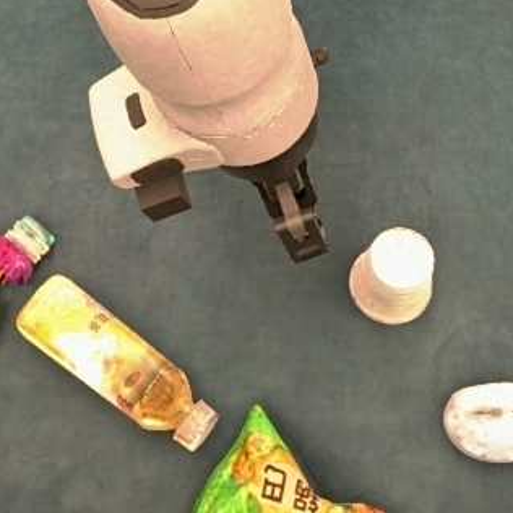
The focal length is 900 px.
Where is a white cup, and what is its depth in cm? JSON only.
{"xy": [406, 276], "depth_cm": 75.8}
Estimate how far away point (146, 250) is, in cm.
85.7
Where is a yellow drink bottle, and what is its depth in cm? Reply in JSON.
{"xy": [93, 351], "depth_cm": 76.4}
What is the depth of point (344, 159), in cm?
88.4
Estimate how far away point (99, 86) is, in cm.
52.6
